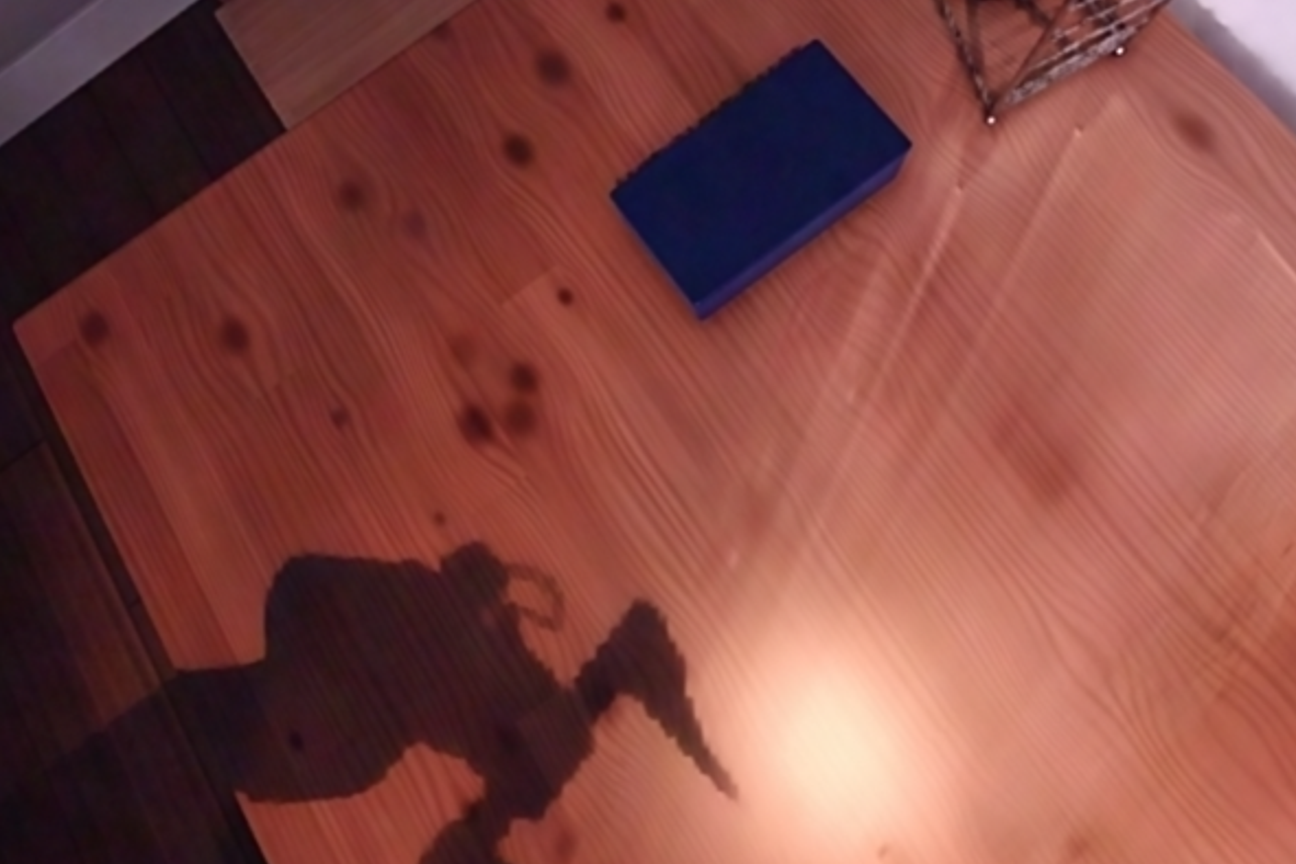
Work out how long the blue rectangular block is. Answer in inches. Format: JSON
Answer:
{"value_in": 6.0}
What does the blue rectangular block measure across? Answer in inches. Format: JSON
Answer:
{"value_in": 3.7}
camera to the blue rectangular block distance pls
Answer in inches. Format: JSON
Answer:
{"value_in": 15.4}
